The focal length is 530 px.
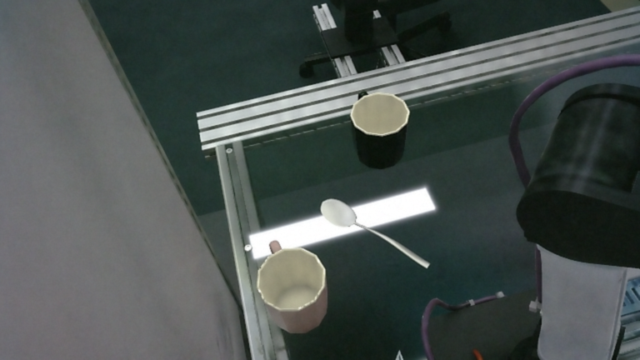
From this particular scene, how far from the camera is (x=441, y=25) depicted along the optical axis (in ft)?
6.85

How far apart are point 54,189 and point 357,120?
22.44 inches

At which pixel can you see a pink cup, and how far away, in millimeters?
[295, 282], 689 millimeters

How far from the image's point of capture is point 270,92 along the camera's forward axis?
200.5 cm

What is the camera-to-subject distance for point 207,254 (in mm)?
662

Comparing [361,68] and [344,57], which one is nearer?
[344,57]

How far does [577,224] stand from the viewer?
0.29 m

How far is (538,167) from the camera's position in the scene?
312mm

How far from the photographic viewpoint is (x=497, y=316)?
0.64 m

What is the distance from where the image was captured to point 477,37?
209.1 centimetres

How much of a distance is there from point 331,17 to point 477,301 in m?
0.63

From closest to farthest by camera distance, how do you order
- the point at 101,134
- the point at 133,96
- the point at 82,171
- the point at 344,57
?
1. the point at 82,171
2. the point at 101,134
3. the point at 133,96
4. the point at 344,57

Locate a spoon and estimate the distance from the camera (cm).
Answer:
(332,213), 75.7 cm

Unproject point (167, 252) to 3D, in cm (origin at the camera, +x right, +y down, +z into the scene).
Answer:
(-13.1, 6.2, 45.6)

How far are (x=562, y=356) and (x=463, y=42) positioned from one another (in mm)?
1814

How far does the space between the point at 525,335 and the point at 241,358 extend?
0.36 meters

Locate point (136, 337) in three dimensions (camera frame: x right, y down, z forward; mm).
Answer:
(-111, 95, 320)

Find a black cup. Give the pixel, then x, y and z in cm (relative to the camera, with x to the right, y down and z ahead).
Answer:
(383, 137), at (8.8, -5.8, 72.9)

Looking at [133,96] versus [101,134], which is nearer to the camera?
[101,134]

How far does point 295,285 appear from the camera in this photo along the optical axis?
69.4 cm
